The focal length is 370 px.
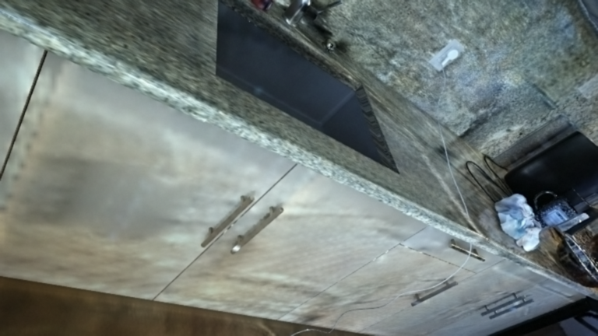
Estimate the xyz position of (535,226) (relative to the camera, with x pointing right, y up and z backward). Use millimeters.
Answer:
(808, -201, -1270)

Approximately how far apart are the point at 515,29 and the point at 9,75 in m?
1.398

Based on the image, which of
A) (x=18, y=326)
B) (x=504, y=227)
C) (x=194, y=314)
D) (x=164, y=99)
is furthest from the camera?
(x=194, y=314)

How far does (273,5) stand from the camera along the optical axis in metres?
1.069

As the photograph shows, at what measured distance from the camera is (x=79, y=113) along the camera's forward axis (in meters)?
0.602

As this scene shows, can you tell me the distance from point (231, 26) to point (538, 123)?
1399mm

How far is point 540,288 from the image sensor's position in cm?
150.3

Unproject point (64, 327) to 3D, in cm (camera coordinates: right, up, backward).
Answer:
(-64.7, -43.9, -102.3)

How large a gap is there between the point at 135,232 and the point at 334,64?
71.3cm

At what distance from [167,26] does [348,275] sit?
0.887m

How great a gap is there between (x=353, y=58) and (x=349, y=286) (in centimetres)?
76.9

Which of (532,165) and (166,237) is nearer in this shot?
(166,237)

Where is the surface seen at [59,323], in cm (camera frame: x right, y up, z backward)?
(-65.9, -42.7, -102.2)

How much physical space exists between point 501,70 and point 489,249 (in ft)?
2.294

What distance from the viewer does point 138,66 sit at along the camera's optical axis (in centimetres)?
52.4

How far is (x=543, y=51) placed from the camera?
134.0cm

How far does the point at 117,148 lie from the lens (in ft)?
2.188

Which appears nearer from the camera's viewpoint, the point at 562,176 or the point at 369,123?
the point at 369,123

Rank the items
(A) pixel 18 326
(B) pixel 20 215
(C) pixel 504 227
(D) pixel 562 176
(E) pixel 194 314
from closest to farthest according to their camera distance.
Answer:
(B) pixel 20 215 < (A) pixel 18 326 < (C) pixel 504 227 < (E) pixel 194 314 < (D) pixel 562 176

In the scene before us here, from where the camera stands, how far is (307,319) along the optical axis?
1.412 metres

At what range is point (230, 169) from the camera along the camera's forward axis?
744mm

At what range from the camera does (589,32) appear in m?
1.303
